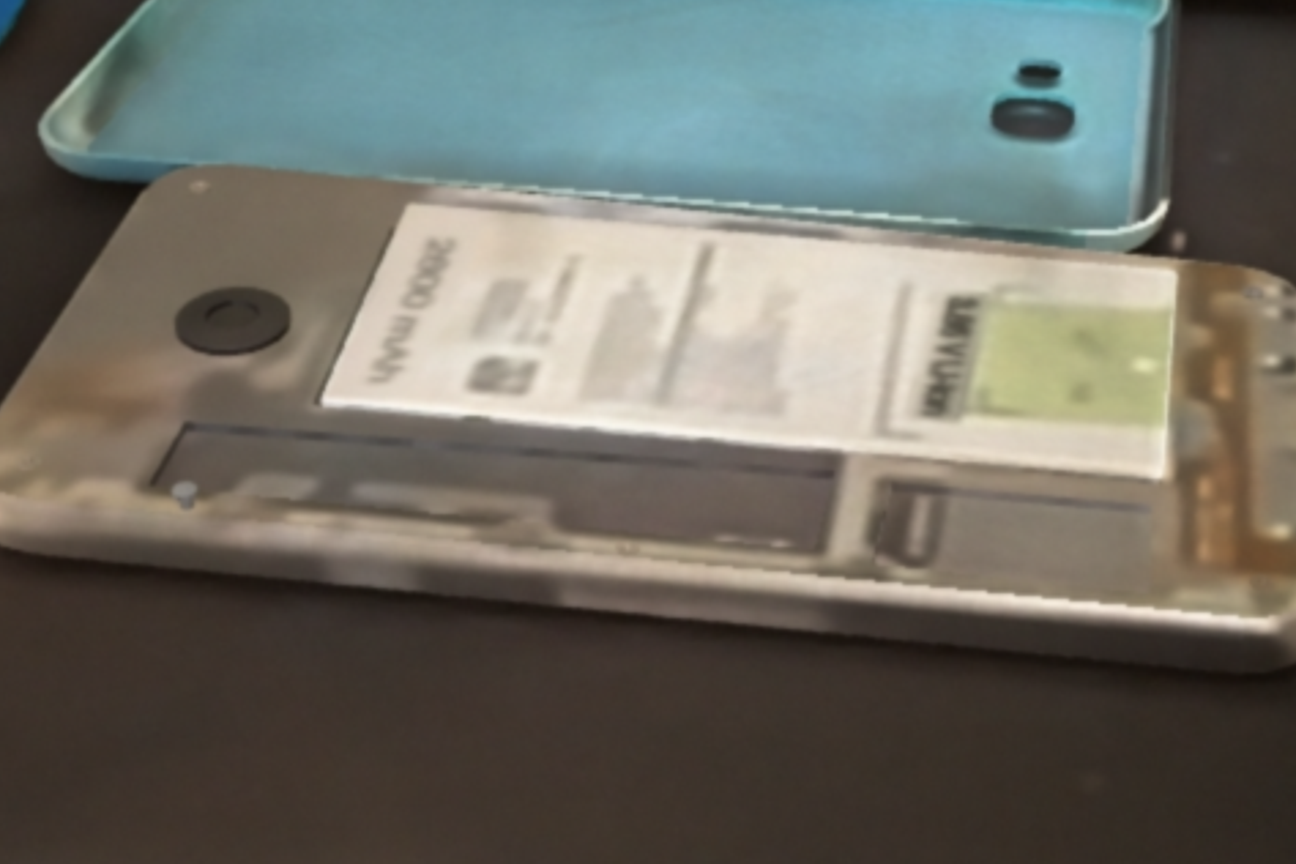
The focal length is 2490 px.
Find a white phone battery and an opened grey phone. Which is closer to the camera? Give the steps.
White phone battery: at (657, 293), depth ≈ 29.0 cm
Opened grey phone: at (280, 477), depth ≈ 26.2 cm
Comparison: 26.2 < 29.0
Closer to the camera: opened grey phone
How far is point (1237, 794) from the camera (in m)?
0.241
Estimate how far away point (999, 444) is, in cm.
26.9
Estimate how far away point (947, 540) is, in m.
0.258
